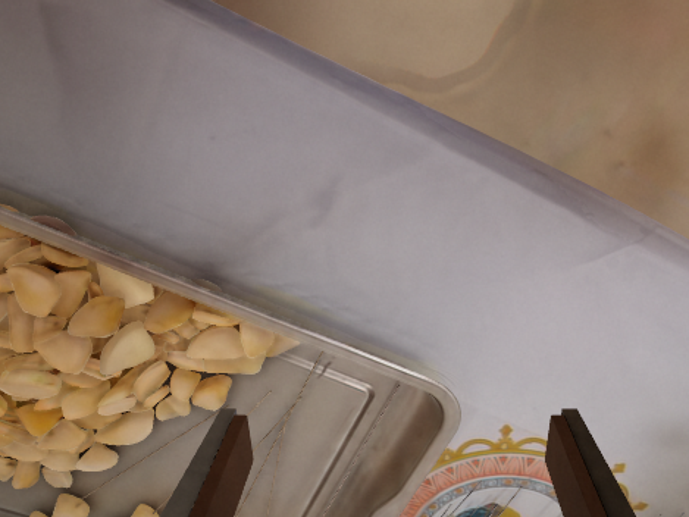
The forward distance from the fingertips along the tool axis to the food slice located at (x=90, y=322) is 20.1 cm.
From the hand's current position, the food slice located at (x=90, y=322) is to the left.
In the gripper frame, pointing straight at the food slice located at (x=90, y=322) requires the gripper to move down.
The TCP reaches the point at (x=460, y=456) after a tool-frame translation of 5.4 cm right, 26.0 cm down and 26.9 cm forward.
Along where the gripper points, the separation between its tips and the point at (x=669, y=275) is 26.4 cm.
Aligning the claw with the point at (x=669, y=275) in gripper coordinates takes 20.6 cm right and 7.6 cm down.
